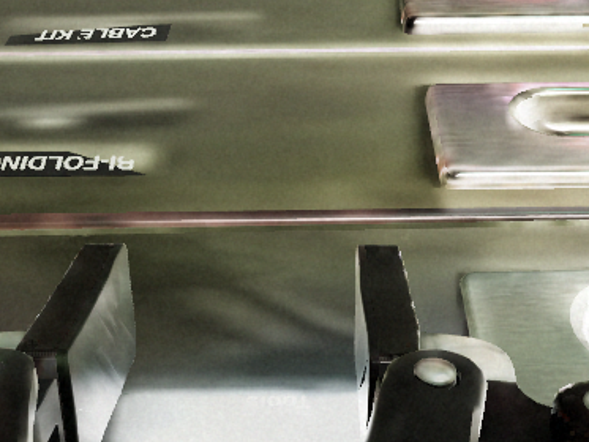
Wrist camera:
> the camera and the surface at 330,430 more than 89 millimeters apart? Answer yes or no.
Yes.
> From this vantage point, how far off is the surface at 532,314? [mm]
Around 200 millimeters.
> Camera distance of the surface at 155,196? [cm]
Around 24.8 centimeters.
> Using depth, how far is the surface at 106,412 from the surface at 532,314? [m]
Around 0.109 meters.
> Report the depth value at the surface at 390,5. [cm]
Around 32.7 centimeters.
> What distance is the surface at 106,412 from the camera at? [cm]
Around 13.0 centimeters.
